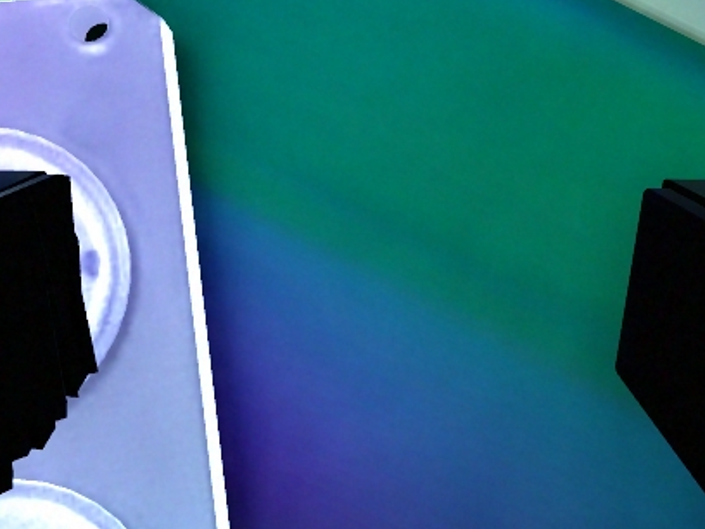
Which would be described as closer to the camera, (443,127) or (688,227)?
(688,227)

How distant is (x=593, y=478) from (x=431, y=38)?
9.2 centimetres

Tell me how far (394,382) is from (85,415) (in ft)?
0.180

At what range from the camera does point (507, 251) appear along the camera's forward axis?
12.2cm

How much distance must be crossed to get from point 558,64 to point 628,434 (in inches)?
2.94

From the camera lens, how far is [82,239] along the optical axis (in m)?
0.117

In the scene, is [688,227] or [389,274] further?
[389,274]

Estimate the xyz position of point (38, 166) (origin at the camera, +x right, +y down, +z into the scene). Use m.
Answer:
(-0.057, -0.018, 0.118)

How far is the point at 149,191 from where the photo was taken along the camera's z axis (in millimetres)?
116

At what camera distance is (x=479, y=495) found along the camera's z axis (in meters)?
0.118

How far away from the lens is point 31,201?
0.069 metres

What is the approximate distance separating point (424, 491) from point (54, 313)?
73 millimetres

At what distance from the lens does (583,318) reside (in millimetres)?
120

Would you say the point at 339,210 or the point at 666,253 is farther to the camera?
the point at 339,210

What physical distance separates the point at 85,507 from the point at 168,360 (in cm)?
2.8

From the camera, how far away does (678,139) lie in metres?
0.123

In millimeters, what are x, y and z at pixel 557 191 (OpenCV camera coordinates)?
(41, -15, 123)

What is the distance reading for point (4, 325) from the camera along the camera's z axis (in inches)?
2.66

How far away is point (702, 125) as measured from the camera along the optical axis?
124mm

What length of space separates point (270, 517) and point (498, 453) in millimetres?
44

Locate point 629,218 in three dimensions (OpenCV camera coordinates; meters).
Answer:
(0.056, -0.009, 0.122)
